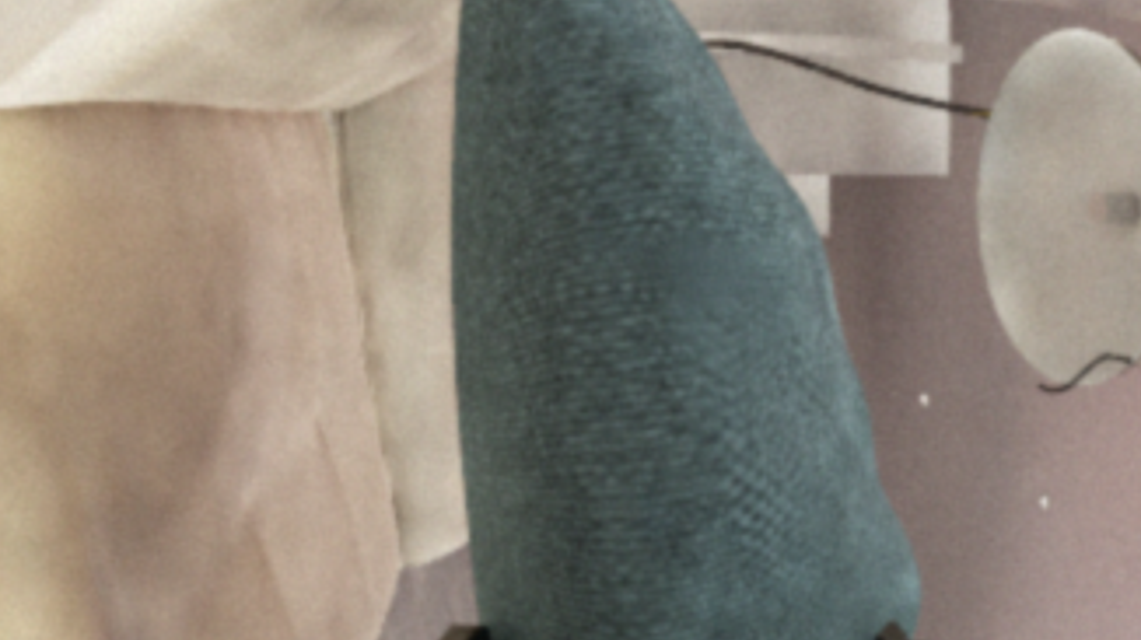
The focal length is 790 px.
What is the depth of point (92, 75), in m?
0.266
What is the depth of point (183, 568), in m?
0.385
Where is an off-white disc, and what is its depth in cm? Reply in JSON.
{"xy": [1065, 134], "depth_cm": 85.5}
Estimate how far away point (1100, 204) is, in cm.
77.0
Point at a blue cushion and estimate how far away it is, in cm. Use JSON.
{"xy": [649, 400], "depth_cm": 9.6}
